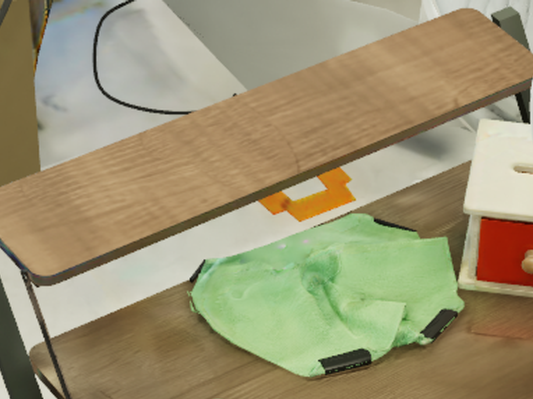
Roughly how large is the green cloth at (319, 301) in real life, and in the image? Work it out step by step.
True size ≈ 25.7 cm
Edge pixels: (219, 333), (450, 260)
Size in pixels = √((450 - 219)² + (333 - 260)²) = 242 px
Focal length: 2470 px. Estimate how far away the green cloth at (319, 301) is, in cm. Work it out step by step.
Depth = focal length · true size / size in pixels = 2470 · 25.7 / 242 = 262.3 cm
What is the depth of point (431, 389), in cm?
245.7
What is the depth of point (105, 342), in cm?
248.7
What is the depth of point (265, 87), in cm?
261.3
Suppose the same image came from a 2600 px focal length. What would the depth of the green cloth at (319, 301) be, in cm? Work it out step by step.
Depth = focal length · true size / size in pixels = 2600 · 25.7 / 242 = 276.1 cm
